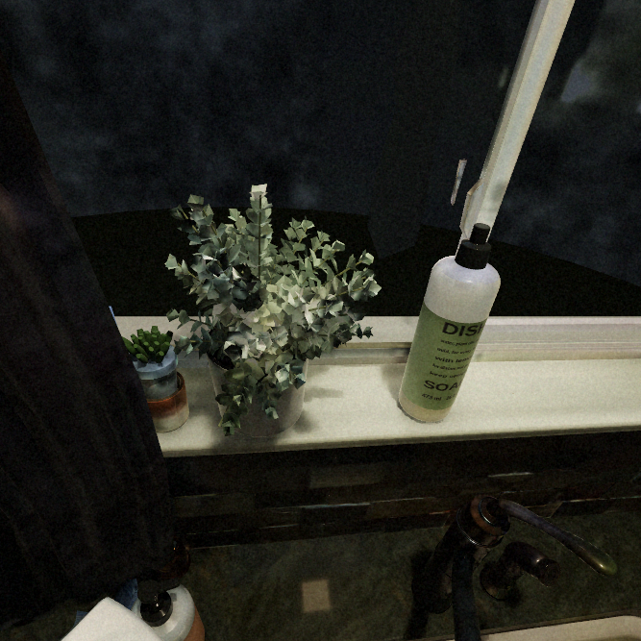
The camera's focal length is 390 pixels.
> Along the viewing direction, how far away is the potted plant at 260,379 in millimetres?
337 millimeters.
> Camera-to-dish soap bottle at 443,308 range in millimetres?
348 millimeters.
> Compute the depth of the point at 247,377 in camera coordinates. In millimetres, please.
304 millimeters.
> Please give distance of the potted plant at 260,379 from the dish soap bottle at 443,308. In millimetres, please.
174 millimeters.
